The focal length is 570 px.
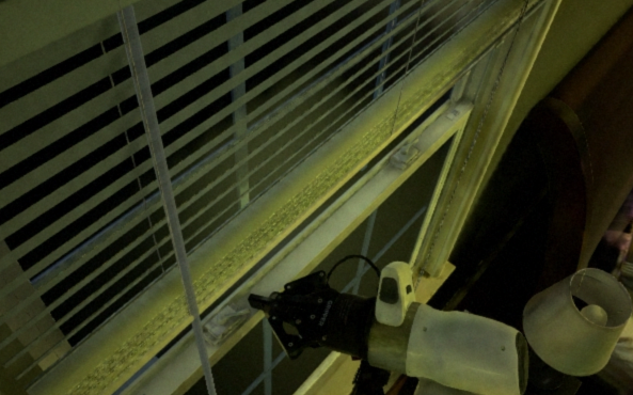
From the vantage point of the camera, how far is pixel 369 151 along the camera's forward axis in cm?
63.3

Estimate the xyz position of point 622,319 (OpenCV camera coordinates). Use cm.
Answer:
(71.8, 28.6, 132.6)

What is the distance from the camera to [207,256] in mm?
492

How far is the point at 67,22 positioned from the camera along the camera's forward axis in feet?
0.828

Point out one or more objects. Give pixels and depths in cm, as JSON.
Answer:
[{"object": "table lamp", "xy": [552, 335], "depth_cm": 132.4}]

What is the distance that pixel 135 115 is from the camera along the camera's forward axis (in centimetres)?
33.9

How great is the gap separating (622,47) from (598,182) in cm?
37.7

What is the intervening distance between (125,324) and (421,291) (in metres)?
1.163

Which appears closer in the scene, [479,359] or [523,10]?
[479,359]

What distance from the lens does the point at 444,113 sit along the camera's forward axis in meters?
1.065

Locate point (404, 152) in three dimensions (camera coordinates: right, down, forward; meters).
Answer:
(0.149, -0.077, 0.971)

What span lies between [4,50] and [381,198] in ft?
2.451

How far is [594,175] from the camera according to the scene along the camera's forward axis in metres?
1.451

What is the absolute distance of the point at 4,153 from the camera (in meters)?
0.278

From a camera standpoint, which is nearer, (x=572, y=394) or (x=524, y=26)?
(x=524, y=26)

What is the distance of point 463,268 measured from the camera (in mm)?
2119

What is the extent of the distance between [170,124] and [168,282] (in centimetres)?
16.0

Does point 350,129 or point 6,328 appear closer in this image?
point 6,328
